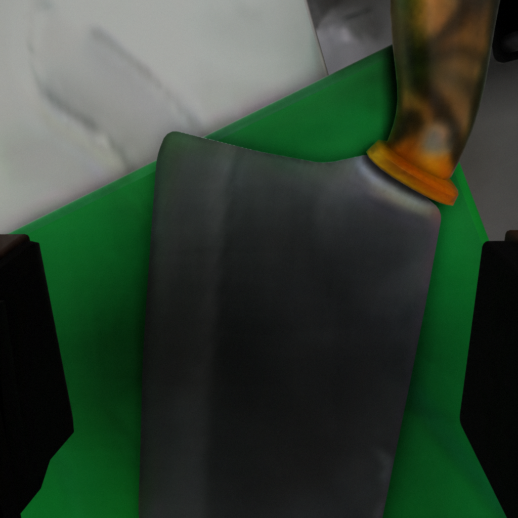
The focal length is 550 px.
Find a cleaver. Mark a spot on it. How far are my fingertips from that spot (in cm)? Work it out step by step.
Where the fingertips would meet: pixel (265, 336), depth ≈ 6.9 cm
Cleaver: pixel (249, 304), depth ≈ 17.6 cm
Forward = object depth - fingertip depth = 17.6 - 6.9 = 10.7 cm
Right of the fingertips ≈ -0.4 cm
Down from the fingertips ≈ 0.5 cm
Straight-line distance = sqrt(forward^2 + right^2 + down^2) = sqrt(10.7^2 + (-0.4)^2 + 0.5^2) = 10.7 cm
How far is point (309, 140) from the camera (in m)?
0.167
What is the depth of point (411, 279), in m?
0.170
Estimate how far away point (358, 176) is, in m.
0.162
